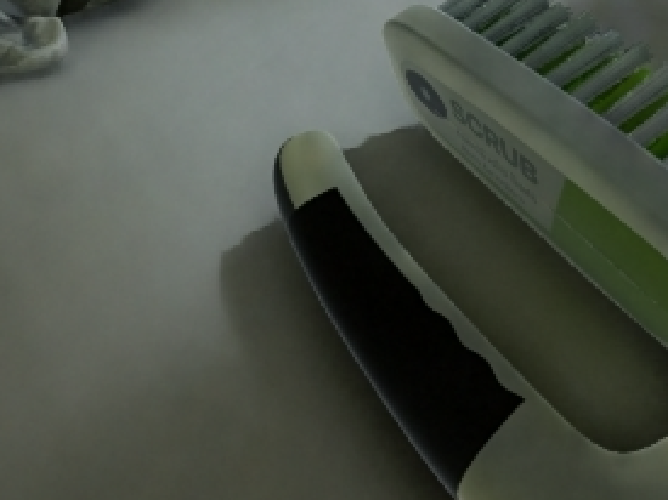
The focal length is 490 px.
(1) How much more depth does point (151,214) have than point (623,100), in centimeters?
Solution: Relative to the camera, point (151,214) is deeper than point (623,100) by 5.6 centimetres.
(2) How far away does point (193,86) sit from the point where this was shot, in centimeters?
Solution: Point (193,86) is at a depth of 15.3 centimetres.
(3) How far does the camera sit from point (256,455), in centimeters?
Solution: The depth of point (256,455) is 8.5 centimetres.
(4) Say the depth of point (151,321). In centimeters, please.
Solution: Point (151,321) lies at roughly 10.3 centimetres from the camera.
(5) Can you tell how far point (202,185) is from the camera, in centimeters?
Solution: Point (202,185) has a depth from the camera of 12.4 centimetres.
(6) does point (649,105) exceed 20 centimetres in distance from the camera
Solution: no
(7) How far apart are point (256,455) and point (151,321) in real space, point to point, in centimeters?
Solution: The real-world distance between point (256,455) and point (151,321) is approximately 3.2 centimetres.
